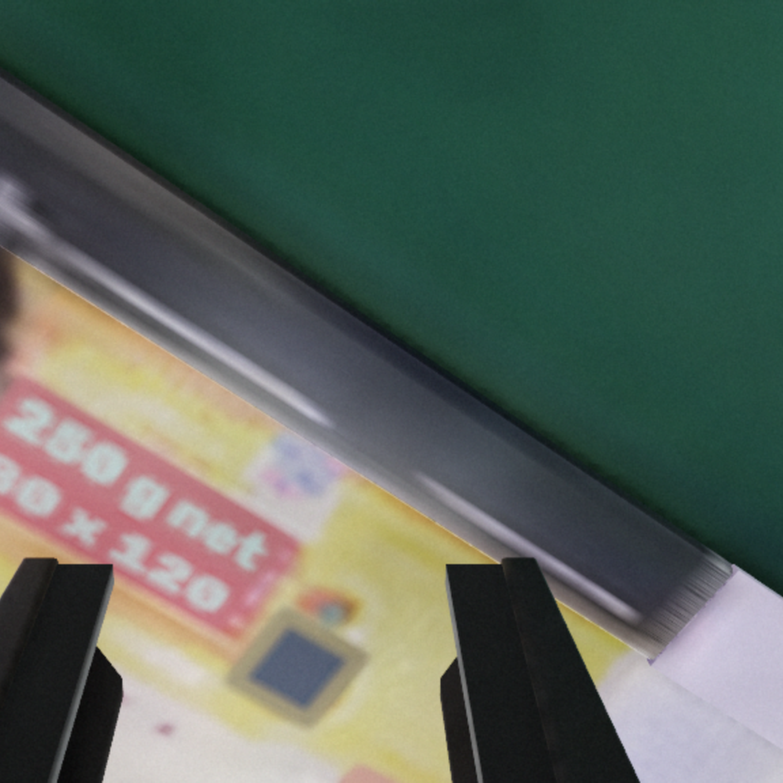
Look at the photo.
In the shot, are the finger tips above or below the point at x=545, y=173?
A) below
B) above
A
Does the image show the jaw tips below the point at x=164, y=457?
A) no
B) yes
B
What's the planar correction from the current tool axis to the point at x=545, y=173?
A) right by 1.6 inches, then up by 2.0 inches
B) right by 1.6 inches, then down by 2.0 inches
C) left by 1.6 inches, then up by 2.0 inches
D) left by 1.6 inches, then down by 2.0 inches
A
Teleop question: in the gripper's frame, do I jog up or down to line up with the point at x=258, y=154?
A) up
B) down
A
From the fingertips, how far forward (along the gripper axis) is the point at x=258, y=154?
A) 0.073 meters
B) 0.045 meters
B
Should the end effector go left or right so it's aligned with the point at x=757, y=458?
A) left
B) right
B
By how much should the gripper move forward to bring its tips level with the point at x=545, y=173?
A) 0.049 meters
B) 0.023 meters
A
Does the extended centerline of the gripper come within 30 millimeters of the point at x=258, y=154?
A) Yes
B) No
B
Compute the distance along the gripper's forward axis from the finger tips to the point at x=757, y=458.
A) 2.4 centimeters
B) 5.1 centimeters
B
